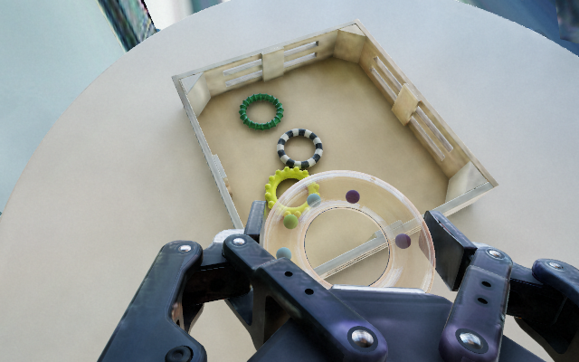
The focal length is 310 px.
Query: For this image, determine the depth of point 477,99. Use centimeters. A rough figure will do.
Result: 46 cm
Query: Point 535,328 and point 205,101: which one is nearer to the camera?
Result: Point 535,328
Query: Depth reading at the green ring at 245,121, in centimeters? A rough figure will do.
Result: 42 cm
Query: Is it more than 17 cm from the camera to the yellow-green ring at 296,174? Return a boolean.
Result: True
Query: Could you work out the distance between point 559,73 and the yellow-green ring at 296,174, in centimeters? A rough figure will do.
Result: 47 cm
